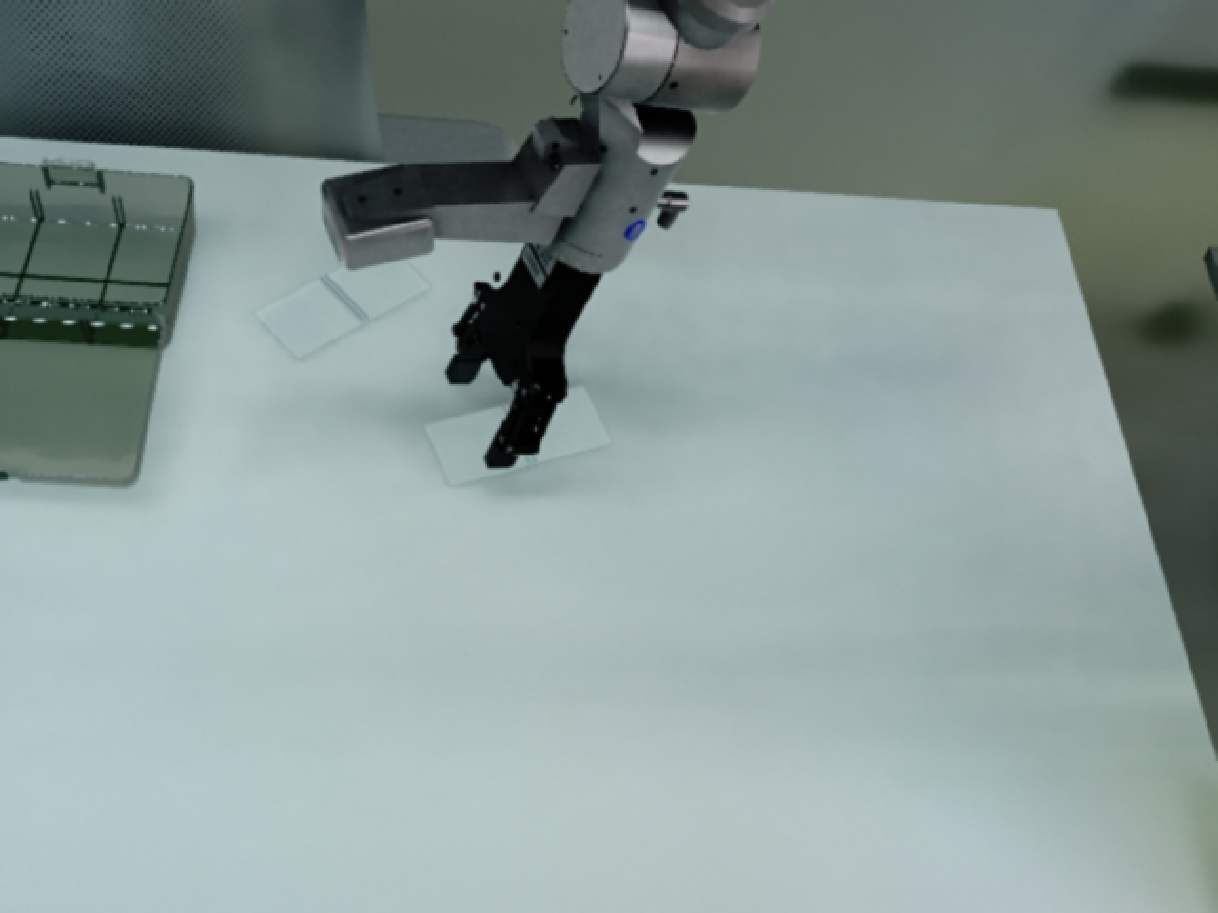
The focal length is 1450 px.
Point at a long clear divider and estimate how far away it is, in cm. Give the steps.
Pixel: (398, 284)
Edge pixels: (274, 336), (411, 264)
Apparent size = sqrt((411 - 274)**2 + (336 - 264)**2) = 155 px
True size ~ 11.0 cm
Depth = focal length * true size / apparent size = 1450 * 11.0 / 155 = 102.9 cm
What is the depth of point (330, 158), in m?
1.083
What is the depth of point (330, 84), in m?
1.046
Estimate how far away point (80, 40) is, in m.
1.056
